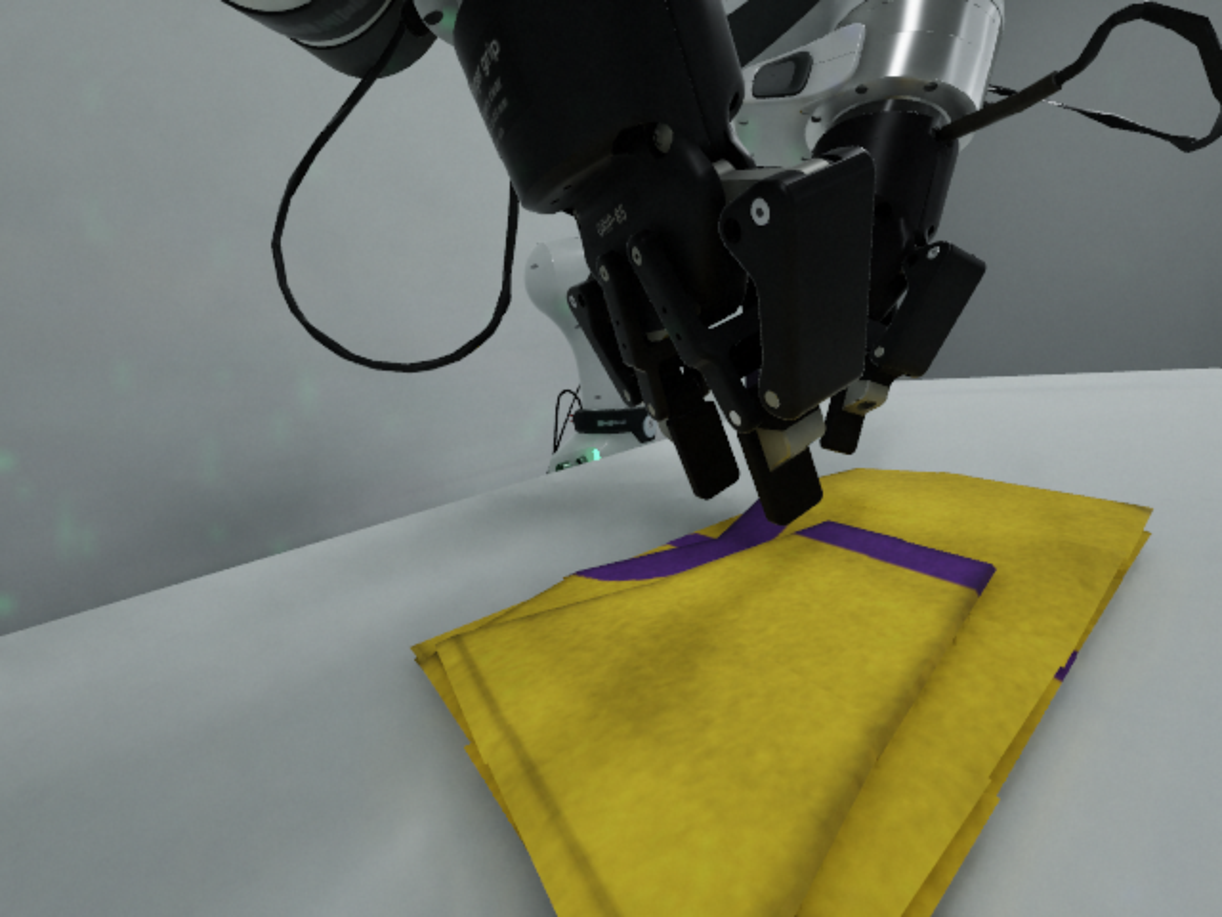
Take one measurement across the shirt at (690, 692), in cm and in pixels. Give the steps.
Physical size ≈ 15.4 cm
Edge pixels: (437, 692), (1055, 692)
Size in the image = 1055 − 437 = 618 px
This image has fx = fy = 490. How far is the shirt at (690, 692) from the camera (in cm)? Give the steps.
Depth = focal length × physical size / size in the image = 490 × 15.4 / 618 = 12.2 cm
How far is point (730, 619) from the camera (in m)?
0.152
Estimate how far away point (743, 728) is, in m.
0.108
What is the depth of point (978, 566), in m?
0.166
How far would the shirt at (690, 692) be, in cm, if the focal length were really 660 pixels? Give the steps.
Depth = focal length × physical size / size in the image = 660 × 15.4 / 618 = 16.4 cm
